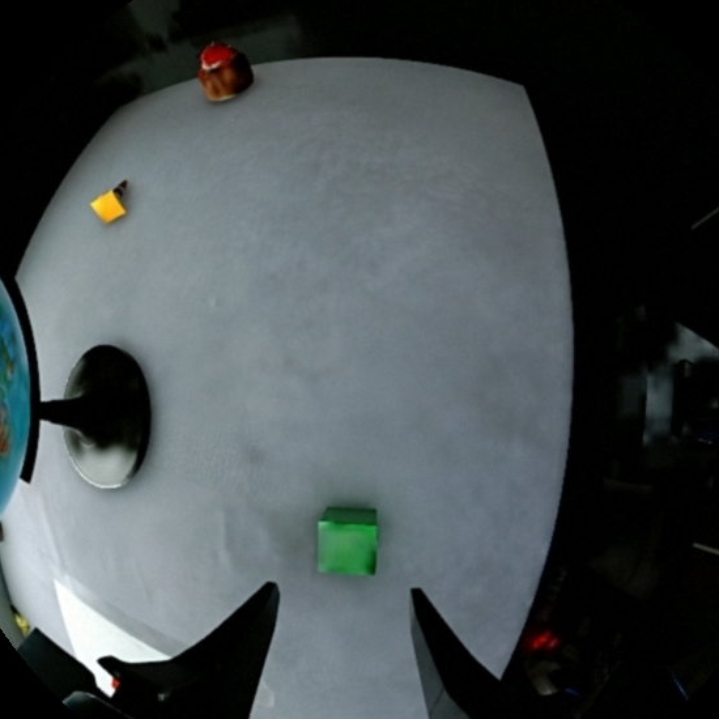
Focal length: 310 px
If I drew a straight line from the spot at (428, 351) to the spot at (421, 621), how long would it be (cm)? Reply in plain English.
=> Roughly 13.1 cm.
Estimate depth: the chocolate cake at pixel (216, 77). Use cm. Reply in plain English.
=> Depth: 19.9 cm.
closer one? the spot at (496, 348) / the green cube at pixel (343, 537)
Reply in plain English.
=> The green cube at pixel (343, 537) is closer to the camera.
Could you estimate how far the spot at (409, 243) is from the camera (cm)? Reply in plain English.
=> 18.0 cm, roughly.
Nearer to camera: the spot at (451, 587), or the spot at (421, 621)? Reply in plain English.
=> The spot at (421, 621) is closest.
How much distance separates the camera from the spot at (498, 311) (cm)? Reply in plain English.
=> The camera is 16.9 cm from the spot at (498, 311).
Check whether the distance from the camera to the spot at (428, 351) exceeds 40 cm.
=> no
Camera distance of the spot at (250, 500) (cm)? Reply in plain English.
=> It's 15.4 cm away.
